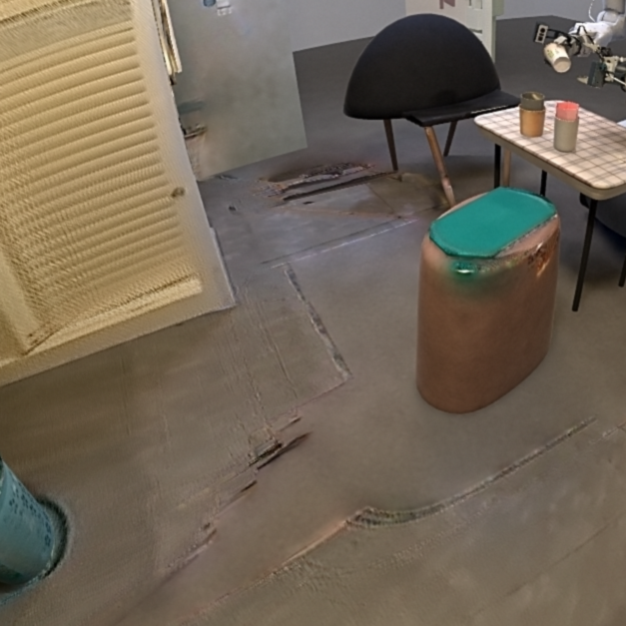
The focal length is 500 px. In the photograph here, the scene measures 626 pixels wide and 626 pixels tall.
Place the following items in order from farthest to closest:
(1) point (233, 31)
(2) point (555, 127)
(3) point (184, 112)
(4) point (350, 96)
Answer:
(3) point (184, 112) > (1) point (233, 31) > (4) point (350, 96) > (2) point (555, 127)

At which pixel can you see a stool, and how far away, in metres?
(501, 325), 1.101 metres

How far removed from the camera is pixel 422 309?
115.6 centimetres

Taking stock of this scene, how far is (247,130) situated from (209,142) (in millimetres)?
219

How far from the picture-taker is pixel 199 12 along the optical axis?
6.964 ft

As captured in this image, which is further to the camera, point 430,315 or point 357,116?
point 357,116

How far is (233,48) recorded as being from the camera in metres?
2.290

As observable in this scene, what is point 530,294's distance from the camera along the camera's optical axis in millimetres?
1101

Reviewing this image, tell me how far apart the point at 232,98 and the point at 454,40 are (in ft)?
4.066

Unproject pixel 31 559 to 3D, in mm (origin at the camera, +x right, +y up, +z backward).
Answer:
(-718, -628, -1024)

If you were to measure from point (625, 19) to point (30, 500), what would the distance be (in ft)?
7.932

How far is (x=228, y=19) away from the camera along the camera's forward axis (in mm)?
2188

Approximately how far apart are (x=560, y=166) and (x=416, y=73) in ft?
2.720

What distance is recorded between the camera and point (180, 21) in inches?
83.57

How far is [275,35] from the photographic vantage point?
7.577 feet

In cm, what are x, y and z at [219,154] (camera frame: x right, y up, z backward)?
(-53.3, 85.7, -262.5)

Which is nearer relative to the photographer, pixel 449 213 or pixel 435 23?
pixel 449 213

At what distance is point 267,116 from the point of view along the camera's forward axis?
8.452 ft
